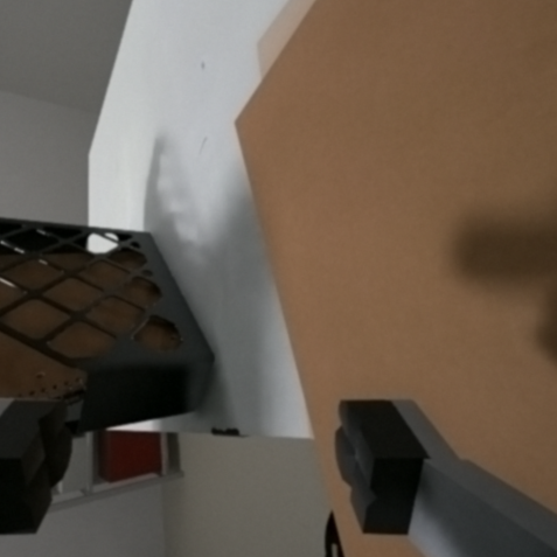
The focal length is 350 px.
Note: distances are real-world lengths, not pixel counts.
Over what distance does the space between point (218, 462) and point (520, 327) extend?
1.887 meters

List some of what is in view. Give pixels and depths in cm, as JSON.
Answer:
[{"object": "black book holder", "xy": [140, 375], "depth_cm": 26.1}]

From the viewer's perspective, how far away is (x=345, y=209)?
0.551ft

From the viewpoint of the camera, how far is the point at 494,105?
0.401 ft

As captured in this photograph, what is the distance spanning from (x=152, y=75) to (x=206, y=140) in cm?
25.5

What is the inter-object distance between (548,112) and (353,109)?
75mm

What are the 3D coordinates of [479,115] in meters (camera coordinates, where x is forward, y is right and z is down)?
(0.125, 0.064, -0.055)

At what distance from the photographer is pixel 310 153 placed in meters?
0.186

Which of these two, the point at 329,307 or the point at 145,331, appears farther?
the point at 145,331

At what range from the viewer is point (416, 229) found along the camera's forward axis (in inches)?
5.59

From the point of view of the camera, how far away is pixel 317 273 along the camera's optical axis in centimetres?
18.1

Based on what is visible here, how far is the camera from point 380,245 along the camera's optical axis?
154 mm

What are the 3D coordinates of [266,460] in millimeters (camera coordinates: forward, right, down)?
(1454, -71, 713)

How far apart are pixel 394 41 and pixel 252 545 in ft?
5.955

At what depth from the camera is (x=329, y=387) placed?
17.4 centimetres

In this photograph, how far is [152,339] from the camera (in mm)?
302

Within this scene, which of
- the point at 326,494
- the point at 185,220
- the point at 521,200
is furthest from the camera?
the point at 326,494

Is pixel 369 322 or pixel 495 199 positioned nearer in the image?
pixel 495 199
